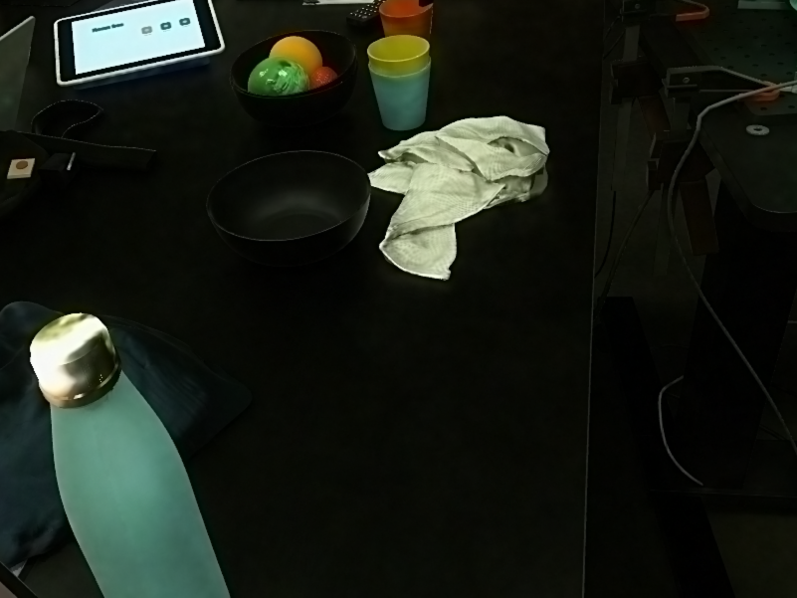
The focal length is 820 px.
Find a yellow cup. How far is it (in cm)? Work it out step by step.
Pixel: (395, 55)
Opposite edges: (368, 55), (428, 55)
Size in the image = 428 - 368 = 60 px
Physical size: about 7.4 cm
Distance from the camera = focal length * physical size / size in the image = 820 * 7.4 / 60 = 101.1 cm
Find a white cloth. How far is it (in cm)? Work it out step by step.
Pixel: (439, 166)
Opposite edges: (398, 208), (547, 185)
Size in the image = sqrt((547 - 398)^2 + (208 - 185)^2) = 151 px
Physical size: about 16.4 cm
Distance from the camera = focal length * physical size / size in the image = 820 * 16.4 / 151 = 89.1 cm
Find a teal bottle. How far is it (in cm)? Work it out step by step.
Pixel: (98, 459)
Opposite edges: (58, 487), (175, 446)
Size in the image = sqrt((175 - 58)^2 + (487 - 446)^2) = 124 px
Physical size: about 6.3 cm
Distance from the camera = focal length * physical size / size in the image = 820 * 6.3 / 124 = 41.7 cm
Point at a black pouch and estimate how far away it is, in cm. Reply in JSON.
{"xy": [46, 162], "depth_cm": 104.1}
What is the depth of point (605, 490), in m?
1.43
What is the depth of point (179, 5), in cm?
140.0
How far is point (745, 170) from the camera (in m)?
0.76
